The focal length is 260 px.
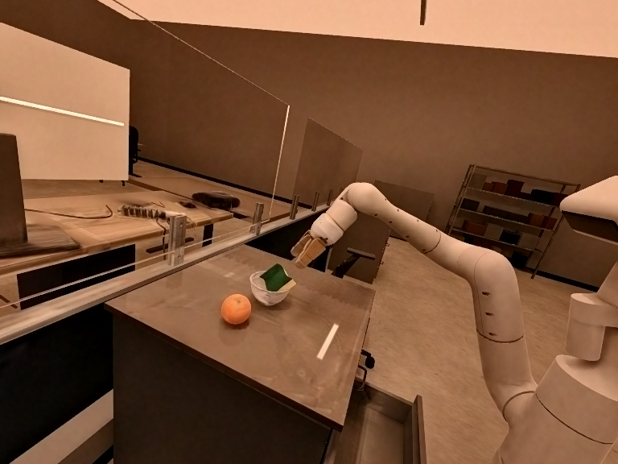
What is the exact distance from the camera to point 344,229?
74.2 centimetres

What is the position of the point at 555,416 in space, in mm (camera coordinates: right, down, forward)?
(559, 419, 586)

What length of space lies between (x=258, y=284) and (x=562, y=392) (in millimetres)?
789

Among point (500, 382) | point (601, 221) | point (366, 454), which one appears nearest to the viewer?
point (601, 221)

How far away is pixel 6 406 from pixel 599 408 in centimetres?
132.0

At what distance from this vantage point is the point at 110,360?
846 mm

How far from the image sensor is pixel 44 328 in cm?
64.1

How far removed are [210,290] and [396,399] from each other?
84.6 centimetres

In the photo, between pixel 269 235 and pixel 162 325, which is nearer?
pixel 162 325

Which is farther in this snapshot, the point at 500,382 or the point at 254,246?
the point at 254,246

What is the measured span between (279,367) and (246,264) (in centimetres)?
50.3

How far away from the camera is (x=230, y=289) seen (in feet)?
2.682

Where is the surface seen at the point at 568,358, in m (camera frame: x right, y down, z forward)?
(0.621, 0.302, 0.619)

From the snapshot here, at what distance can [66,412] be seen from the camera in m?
0.757

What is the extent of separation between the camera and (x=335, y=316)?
0.797m

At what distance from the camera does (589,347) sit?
1.805ft

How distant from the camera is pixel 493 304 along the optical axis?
2.206 ft
